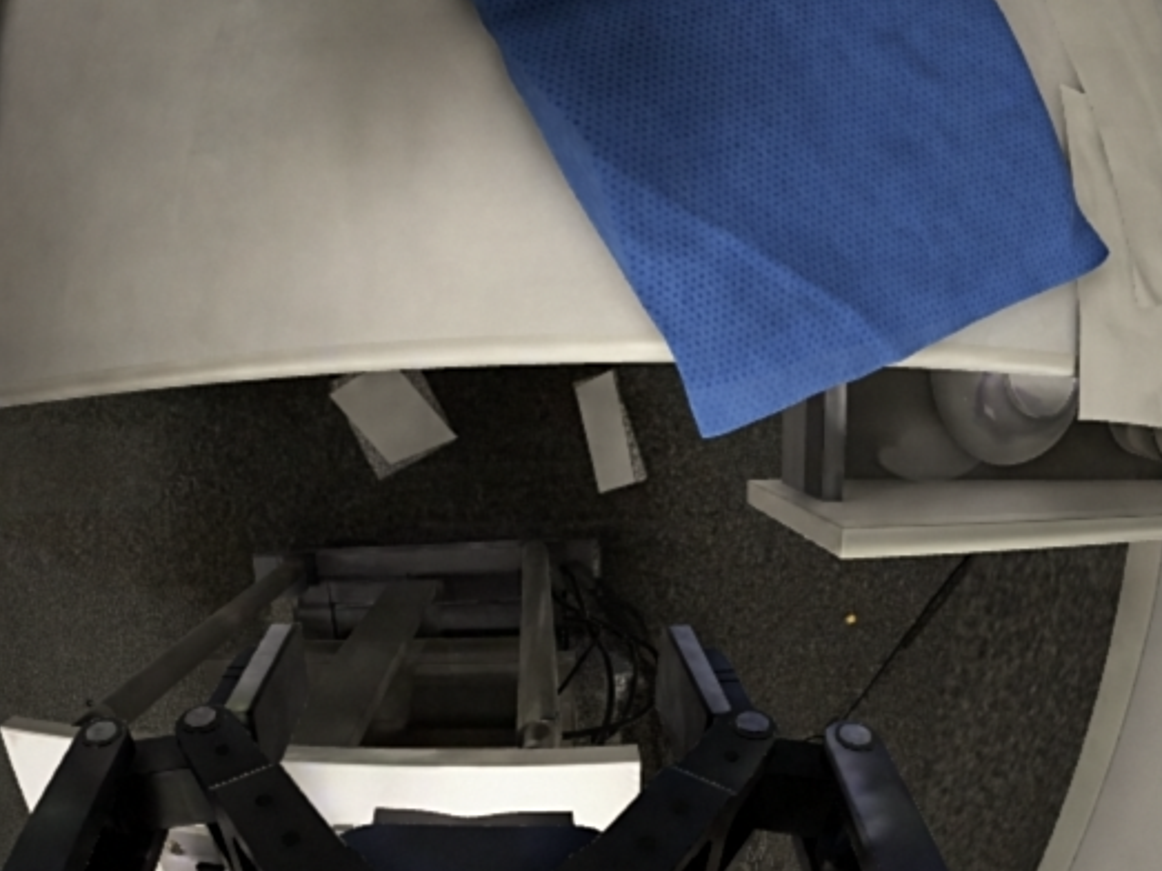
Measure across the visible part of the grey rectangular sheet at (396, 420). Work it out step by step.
Actual size ≈ 17.4 cm
Endpoints: (358, 375), (422, 450)
Size in pixels = √((422 − 358)² + (450 − 375)²) = 99 px
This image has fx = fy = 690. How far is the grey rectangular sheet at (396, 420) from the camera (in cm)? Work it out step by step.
Distance = focal length × actual size / size in pixels = 690 × 17.4 / 99 = 121.3 cm
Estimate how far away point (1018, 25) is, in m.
0.225
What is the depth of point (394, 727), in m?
0.938
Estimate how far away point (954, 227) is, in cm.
24.9
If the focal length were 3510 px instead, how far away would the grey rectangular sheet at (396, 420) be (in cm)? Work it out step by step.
Distance = focal length × actual size / size in pixels = 3510 × 17.4 / 99 = 616.9 cm
